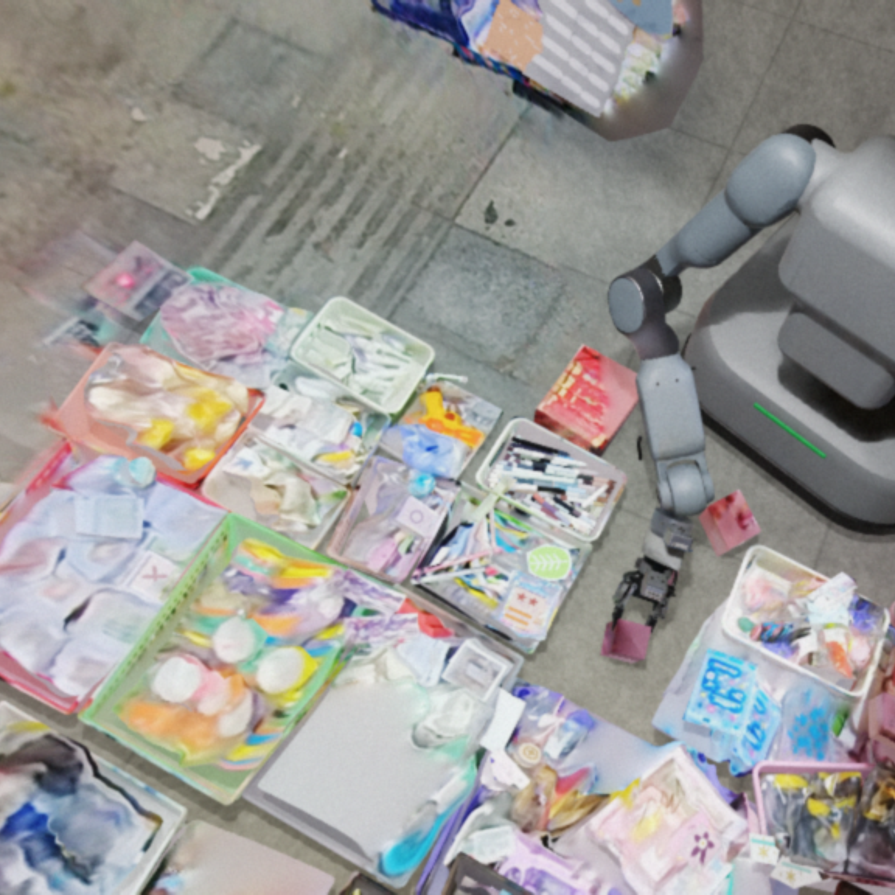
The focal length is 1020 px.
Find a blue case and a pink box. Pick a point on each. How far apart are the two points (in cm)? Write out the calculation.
Blue case: at (710, 698), depth ≈ 171.2 cm
Pink box: at (630, 650), depth ≈ 184.6 cm
Gap across the image ≈ 12.5 cm
Depth gap = 184.6 − 171.2 = 13.4 cm
Distance = √(gap across the image² + depth gap²) = √(12.5² + 13.4²) = 18.3 cm
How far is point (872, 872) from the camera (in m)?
1.586
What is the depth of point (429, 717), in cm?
176.0
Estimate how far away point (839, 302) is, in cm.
149.5
